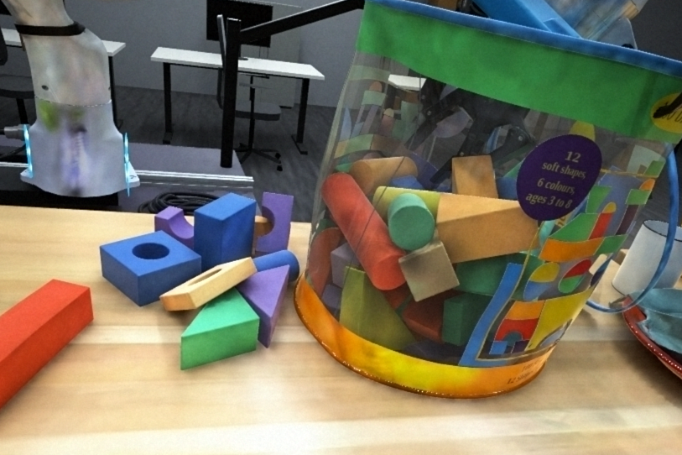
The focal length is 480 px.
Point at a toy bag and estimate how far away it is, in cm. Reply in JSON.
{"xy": [497, 132], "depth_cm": 33.2}
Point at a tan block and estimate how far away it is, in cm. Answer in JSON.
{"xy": [215, 285], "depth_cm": 44.4}
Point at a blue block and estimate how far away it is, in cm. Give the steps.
Position in the image: (145, 261)
Endpoints: (106, 279), (200, 256)
Size in the image = √((200 - 106)² + (279 - 256)²) = 97 px
True size ≈ 10.3 cm
Depth = focal length × true size / size in the image = 480 × 10.3 / 97 = 51.0 cm
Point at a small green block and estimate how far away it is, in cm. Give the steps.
Position in the image: (231, 328)
Endpoints: (181, 335), (257, 314)
Size in the image = √((257 - 181)² + (335 - 314)²) = 79 px
True size ≈ 7.3 cm
Depth = focal length × true size / size in the image = 480 × 7.3 / 79 = 44.4 cm
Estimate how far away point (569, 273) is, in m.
0.400
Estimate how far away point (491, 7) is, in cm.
39.0
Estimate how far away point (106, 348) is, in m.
0.430
